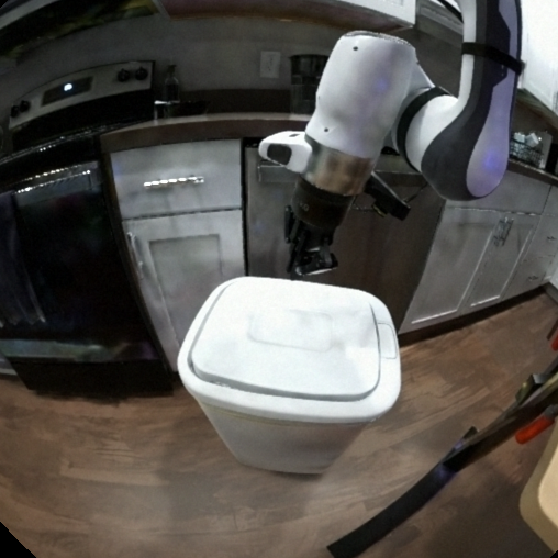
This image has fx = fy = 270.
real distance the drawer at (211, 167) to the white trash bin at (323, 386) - 18.8 in
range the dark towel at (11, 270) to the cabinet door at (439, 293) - 57.2 in
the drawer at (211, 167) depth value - 20.9 in
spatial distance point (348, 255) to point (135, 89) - 38.7 in
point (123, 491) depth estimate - 23.4 in
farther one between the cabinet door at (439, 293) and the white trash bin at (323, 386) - the cabinet door
